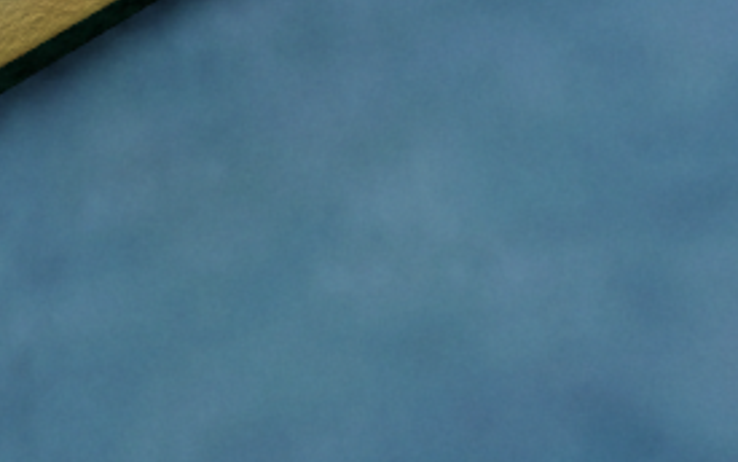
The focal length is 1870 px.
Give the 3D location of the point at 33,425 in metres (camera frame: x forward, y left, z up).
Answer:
(0.223, 0.040, -0.023)

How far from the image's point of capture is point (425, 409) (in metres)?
0.222

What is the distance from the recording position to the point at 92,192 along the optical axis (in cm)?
23.8

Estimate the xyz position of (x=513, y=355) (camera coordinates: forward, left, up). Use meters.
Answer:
(0.225, -0.017, -0.015)

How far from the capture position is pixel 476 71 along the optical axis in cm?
24.5

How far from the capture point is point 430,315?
0.747 ft

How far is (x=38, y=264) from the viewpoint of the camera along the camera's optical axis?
0.233 meters

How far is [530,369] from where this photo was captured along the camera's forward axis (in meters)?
0.224

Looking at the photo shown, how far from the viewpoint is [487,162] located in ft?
0.780

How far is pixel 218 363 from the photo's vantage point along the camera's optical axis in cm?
22.6

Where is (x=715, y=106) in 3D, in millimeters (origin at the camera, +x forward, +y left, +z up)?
(241, -44, 16)

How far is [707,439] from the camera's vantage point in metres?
0.219
